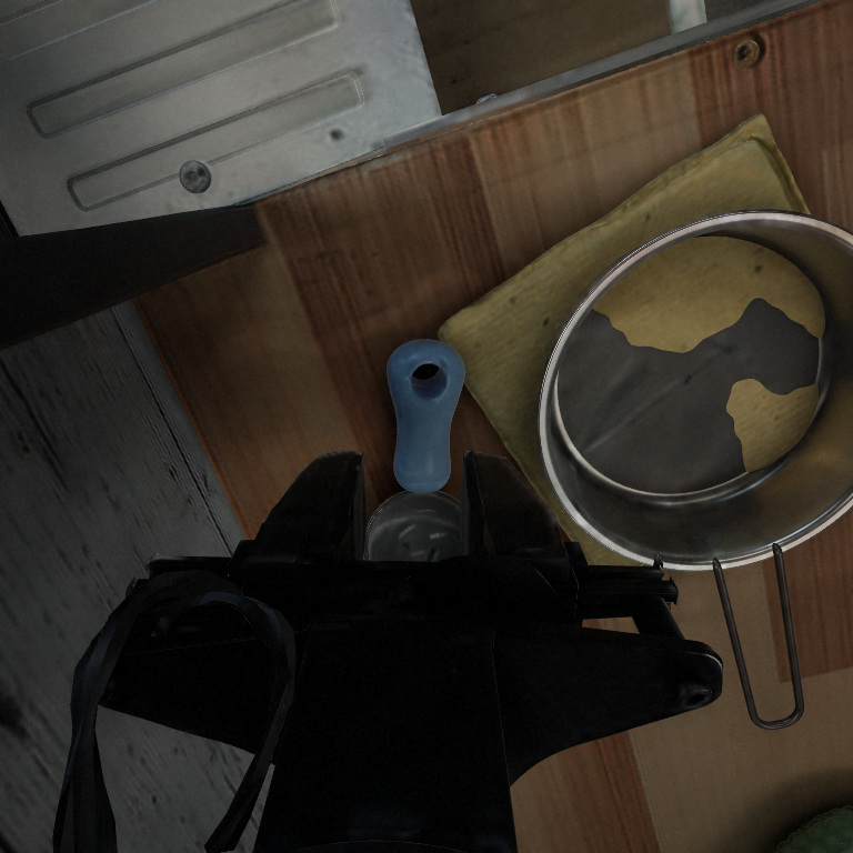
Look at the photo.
end effector centering move for pixel (721,829) (cm): 12.8 to the right, then 18.4 down
the silver metal pan located at (656,431) observed depth (cm): 19.5
required fingertip move to reach pixel (532,379) (cm): 3.5 to the right, then 1.7 up, then 3.9 forward
